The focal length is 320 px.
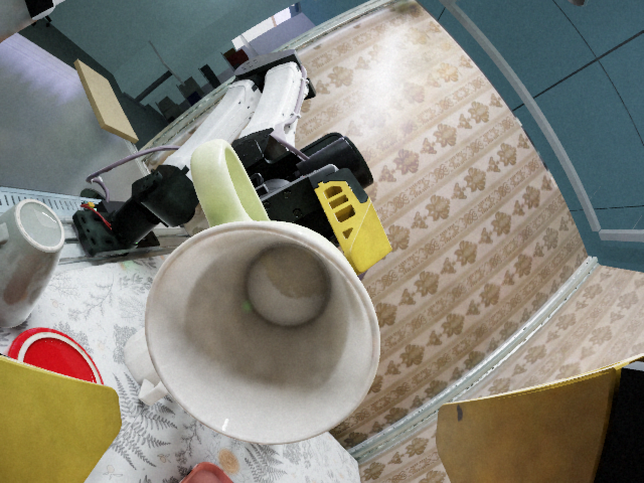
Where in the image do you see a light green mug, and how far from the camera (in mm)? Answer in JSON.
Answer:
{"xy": [217, 324], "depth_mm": 153}

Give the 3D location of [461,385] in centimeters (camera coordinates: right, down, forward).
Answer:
(37.8, 39.2, 74.0)

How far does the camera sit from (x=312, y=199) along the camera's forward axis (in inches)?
8.45

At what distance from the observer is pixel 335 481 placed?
0.529 metres

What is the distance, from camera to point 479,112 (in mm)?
750

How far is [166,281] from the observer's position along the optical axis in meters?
0.099

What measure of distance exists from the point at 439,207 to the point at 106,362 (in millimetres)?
754

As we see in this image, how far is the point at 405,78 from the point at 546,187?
1.699 ft

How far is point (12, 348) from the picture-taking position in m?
0.120

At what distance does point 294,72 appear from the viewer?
433 millimetres

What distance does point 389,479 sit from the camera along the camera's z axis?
62.5cm

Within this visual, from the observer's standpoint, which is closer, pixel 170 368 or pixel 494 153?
pixel 170 368

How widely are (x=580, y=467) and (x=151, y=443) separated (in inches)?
14.49

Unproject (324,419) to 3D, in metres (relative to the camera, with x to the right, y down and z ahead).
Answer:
(0.001, 0.065, 0.103)

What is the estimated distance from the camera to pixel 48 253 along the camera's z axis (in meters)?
0.178

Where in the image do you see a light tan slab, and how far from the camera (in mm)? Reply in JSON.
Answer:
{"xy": [103, 98], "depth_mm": 636}

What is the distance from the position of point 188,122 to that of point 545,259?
42.03 inches

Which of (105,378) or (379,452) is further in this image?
(379,452)

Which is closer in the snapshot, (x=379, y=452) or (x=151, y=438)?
(x=151, y=438)
